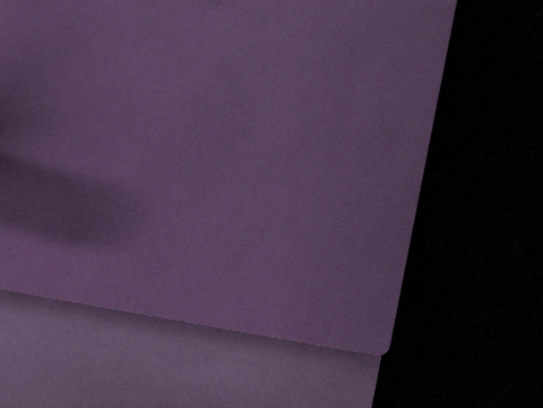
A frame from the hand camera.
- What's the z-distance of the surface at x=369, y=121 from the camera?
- approx. 198 mm
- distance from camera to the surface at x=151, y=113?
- approx. 190 mm
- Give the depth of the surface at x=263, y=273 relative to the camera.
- approx. 194 mm
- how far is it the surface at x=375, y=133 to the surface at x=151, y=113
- approx. 56 mm
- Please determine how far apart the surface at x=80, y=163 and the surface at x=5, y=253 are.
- approx. 28 mm
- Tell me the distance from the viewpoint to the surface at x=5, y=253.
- approx. 186 mm
